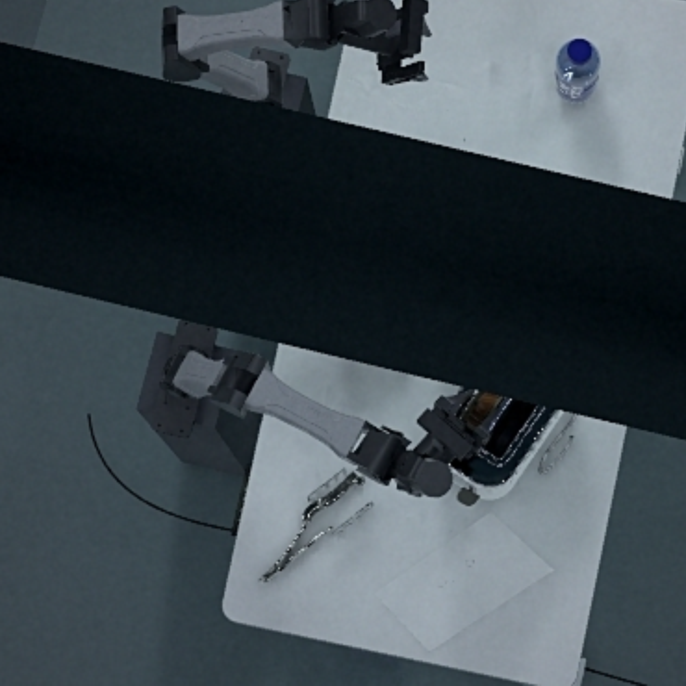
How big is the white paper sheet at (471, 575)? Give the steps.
True size: about 23.9 cm
Endpoints: (402, 624), (521, 541)
Size in the image = sqrt((521 - 402)^2 + (624 - 541)^2) = 145 px
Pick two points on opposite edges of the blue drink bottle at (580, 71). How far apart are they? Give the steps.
True size: about 7.4 cm
Endpoints: (554, 71), (598, 71)
Size in the image = 598 - 554 = 44 px
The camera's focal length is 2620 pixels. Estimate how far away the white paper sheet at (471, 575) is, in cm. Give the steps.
Depth = focal length * true size / size in the image = 2620 * 23.9 / 145 = 431.8 cm
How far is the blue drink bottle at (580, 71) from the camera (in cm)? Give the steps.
Depth = focal length * true size / size in the image = 2620 * 7.4 / 44 = 440.6 cm
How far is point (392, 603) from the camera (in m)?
4.32
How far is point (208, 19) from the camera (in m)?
4.13
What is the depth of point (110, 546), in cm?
514.4
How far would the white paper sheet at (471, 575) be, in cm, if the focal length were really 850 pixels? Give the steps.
Depth = focal length * true size / size in the image = 850 * 23.9 / 145 = 140.1 cm
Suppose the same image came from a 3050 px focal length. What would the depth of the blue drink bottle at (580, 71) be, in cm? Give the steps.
Depth = focal length * true size / size in the image = 3050 * 7.4 / 44 = 513.0 cm
